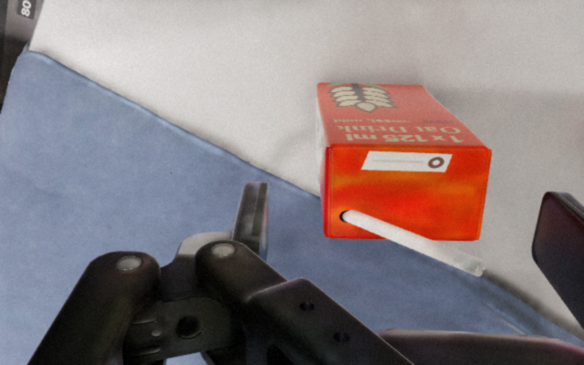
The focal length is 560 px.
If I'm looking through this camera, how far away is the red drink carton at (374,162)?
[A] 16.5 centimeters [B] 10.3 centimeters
[A]
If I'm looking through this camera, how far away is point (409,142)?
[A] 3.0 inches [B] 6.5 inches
[B]
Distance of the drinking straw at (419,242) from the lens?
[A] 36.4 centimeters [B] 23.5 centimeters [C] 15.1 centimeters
[C]
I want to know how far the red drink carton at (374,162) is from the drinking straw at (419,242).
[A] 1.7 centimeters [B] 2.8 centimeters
[B]
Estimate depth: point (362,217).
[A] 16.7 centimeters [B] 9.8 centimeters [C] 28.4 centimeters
[A]
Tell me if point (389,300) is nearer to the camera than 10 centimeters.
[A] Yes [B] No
[B]
